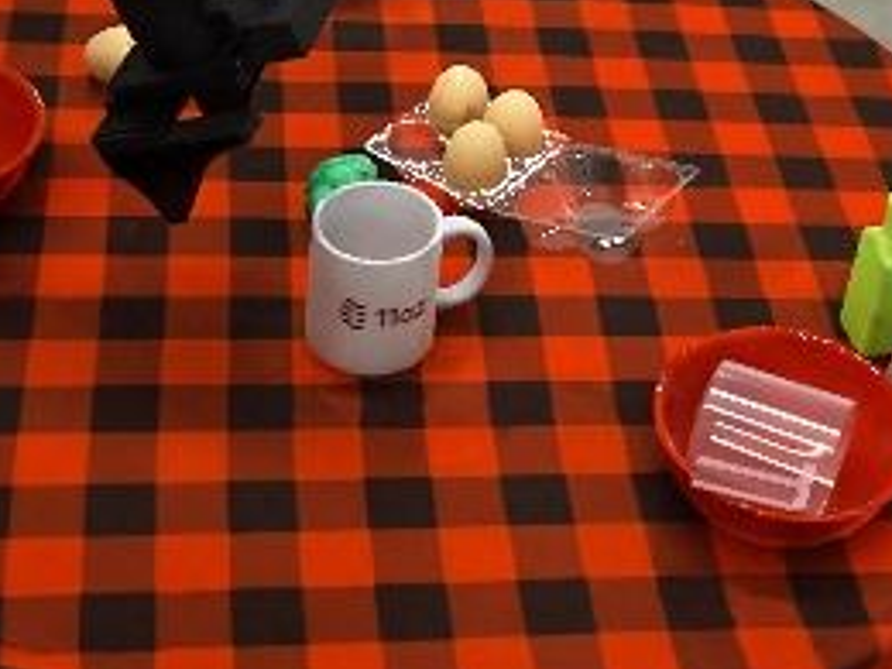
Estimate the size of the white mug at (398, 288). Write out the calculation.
Actual size: about 11.9 cm
Endpoints: (393, 373), (405, 185)
Size in pixels = sqrt((405 - 393)^2 + (373 - 185)^2) = 188 px
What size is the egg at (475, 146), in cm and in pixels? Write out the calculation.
Actual size: about 4.9 cm
Endpoints: (475, 120), (475, 191)
Size in pixels = 191 - 120 = 71 px
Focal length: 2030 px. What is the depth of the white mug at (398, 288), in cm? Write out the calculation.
Distance from the camera = focal length * actual size / size in pixels = 2030 * 11.9 / 188 = 128.5 cm
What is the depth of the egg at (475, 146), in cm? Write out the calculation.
Distance from the camera = focal length * actual size / size in pixels = 2030 * 4.9 / 71 = 140.1 cm
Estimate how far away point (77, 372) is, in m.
1.254
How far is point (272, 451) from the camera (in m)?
1.224
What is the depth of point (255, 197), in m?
1.412
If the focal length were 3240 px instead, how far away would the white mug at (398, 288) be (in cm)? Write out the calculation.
Distance from the camera = focal length * actual size / size in pixels = 3240 * 11.9 / 188 = 205.1 cm
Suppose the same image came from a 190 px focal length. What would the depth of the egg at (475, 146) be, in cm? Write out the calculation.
Distance from the camera = focal length * actual size / size in pixels = 190 * 4.9 / 71 = 13.1 cm
